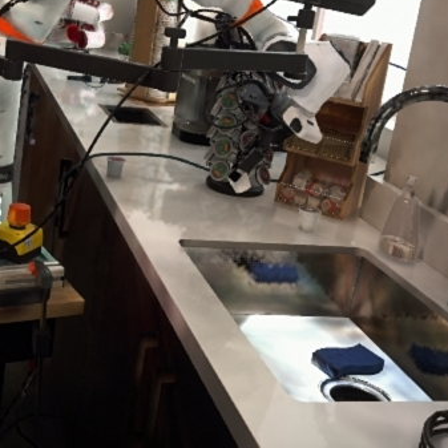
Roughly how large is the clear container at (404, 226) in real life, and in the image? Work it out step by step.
True size ≈ 12.8 cm
Edges: (395, 259), (410, 198)
Size in pixels = √((410 − 395)² + (259 − 198)²) = 63 px
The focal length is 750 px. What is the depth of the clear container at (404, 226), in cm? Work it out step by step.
Distance = focal length × true size / size in pixels = 750 × 12.8 / 63 = 152.4 cm
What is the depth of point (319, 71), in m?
1.50
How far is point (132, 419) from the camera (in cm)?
132.3
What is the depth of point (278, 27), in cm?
156.2
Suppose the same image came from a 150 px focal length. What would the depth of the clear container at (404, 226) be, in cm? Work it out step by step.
Distance = focal length × true size / size in pixels = 150 × 12.8 / 63 = 30.5 cm
